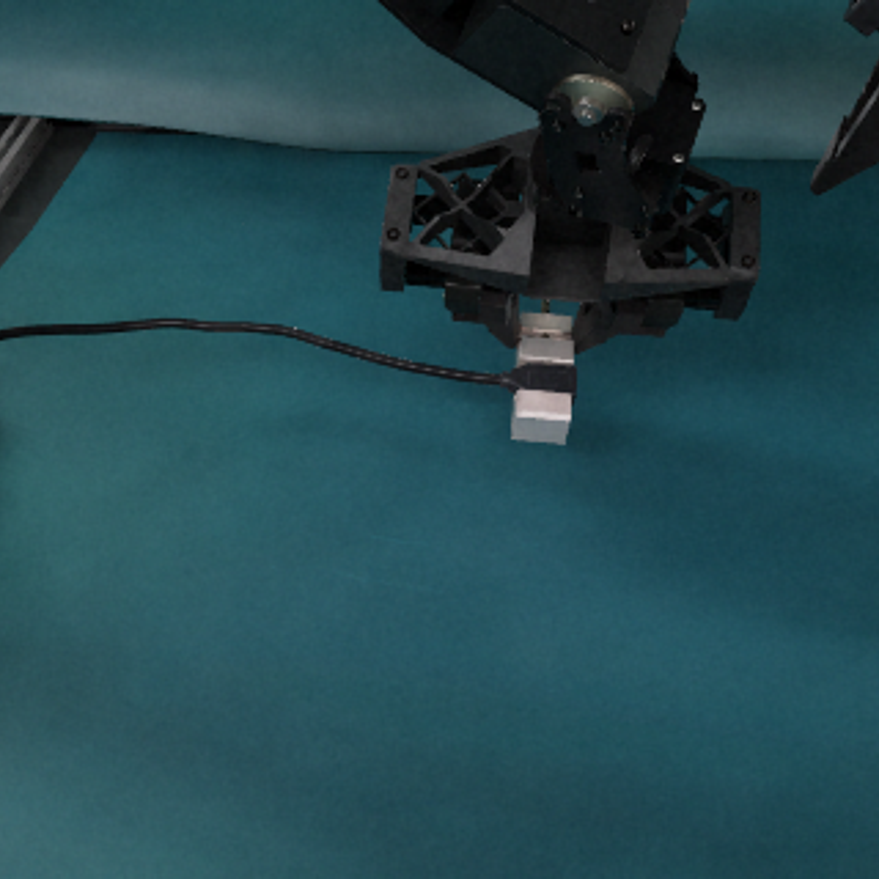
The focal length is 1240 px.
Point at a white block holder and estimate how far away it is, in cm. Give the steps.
Position in the image: (553, 424)
Edges: (514, 414), (570, 419)
Span in pixels = √((570 - 514)² + (419 - 414)²) = 56 px
True span ≈ 2.6 cm
Depth = focal length · true span / span in pixels = 1240 · 2.6 / 56 = 57.6 cm
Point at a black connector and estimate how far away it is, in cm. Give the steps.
Position in the image: (528, 372)
Edges: (499, 379), (576, 386)
Span in pixels = √((576 - 499)² + (386 - 379)²) = 77 px
True span ≈ 3.5 cm
Depth = focal length · true span / span in pixels = 1240 · 3.5 / 77 = 56.4 cm
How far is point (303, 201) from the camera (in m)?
0.803
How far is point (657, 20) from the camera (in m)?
0.390
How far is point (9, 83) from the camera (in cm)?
88.5
